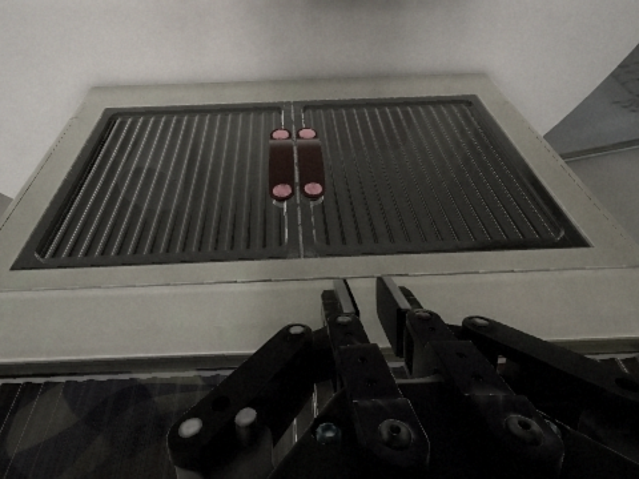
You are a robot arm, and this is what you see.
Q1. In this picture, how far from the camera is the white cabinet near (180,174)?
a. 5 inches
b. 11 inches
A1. b.

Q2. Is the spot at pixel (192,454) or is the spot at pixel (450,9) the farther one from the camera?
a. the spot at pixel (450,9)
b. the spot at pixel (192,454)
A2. a.

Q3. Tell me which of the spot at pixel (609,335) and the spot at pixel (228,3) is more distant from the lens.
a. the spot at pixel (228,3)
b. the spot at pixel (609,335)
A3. a.

